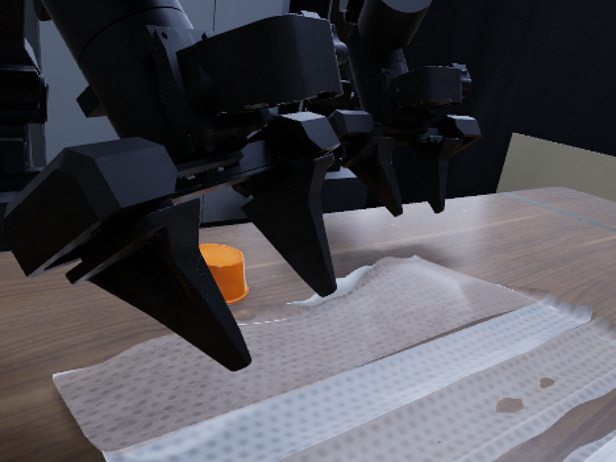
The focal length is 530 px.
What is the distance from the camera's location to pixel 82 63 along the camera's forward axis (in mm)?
247

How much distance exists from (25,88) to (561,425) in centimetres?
60.0

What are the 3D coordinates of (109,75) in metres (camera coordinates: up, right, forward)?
(0.068, -0.087, 0.238)

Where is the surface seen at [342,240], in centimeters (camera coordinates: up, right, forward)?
(-1.1, 4.1, 62.6)

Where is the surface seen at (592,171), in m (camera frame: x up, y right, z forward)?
(0.232, 1.123, 2.129)

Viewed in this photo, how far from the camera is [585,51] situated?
215.1 centimetres

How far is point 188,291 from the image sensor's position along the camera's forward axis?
21.0cm

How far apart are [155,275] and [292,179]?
0.11m

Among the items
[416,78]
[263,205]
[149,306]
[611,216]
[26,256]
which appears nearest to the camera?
[26,256]

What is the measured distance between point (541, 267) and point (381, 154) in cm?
26.1

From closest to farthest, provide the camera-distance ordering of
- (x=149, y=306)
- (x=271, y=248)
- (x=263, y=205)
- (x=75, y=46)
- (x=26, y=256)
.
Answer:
(x=26, y=256), (x=149, y=306), (x=75, y=46), (x=263, y=205), (x=271, y=248)

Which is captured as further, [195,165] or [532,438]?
[532,438]

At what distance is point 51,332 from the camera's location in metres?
0.37

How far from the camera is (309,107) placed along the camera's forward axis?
893mm

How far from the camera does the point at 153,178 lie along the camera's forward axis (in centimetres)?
19.0

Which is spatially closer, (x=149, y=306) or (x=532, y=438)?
(x=149, y=306)

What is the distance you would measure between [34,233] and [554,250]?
660mm

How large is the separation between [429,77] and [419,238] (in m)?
0.23

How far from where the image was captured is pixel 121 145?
19.2 cm

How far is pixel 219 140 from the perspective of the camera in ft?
0.89

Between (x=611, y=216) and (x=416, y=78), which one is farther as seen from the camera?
(x=611, y=216)

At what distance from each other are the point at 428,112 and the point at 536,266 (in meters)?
0.23

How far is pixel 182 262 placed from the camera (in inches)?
8.07
